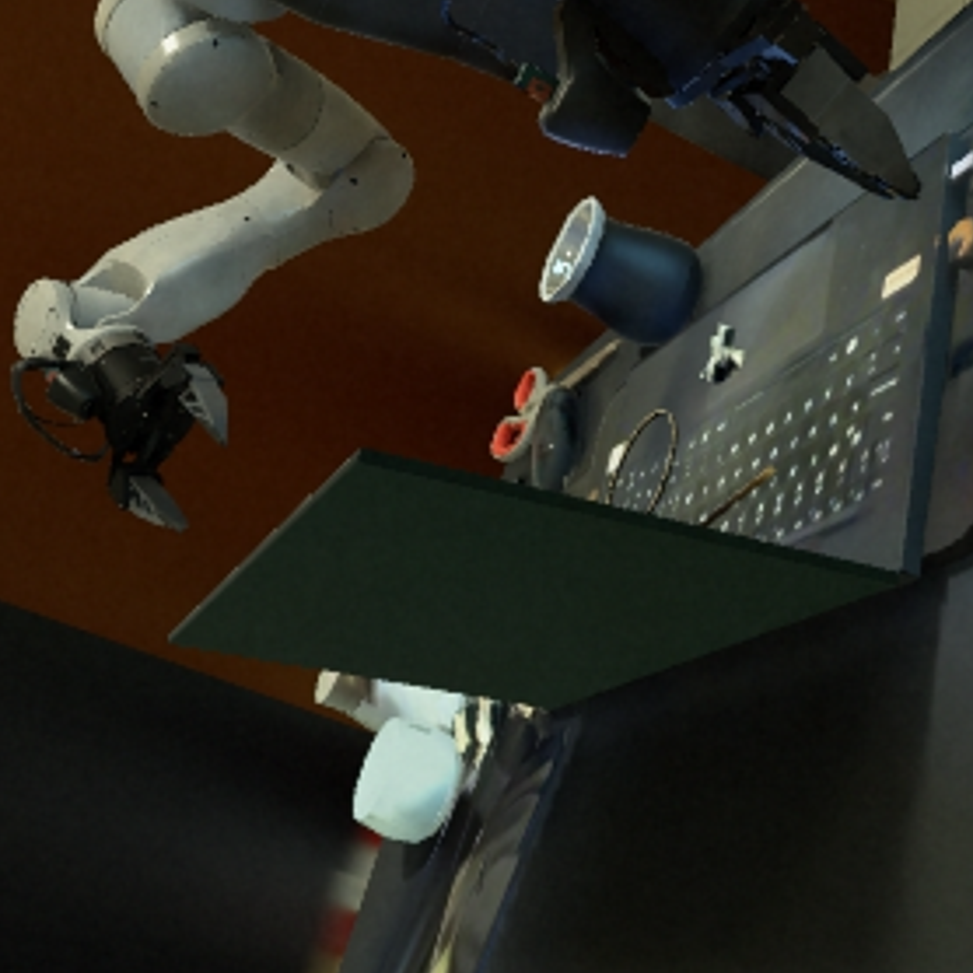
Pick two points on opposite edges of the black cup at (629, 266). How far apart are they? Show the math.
Actual size ≈ 7.7 cm
Endpoints: (602, 323), (648, 227)
Size in pixels = √((648 - 602)² + (323 - 227)²) = 106 px
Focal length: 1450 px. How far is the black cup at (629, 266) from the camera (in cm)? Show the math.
Distance from the camera = focal length · actual size / size in pixels = 1450 · 7.7 / 106 = 105.3 cm
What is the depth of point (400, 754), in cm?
106.2
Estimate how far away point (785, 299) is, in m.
0.840
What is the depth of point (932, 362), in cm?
67.4
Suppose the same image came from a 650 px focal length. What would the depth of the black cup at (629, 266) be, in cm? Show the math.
Distance from the camera = focal length · actual size / size in pixels = 650 · 7.7 / 106 = 47.2 cm
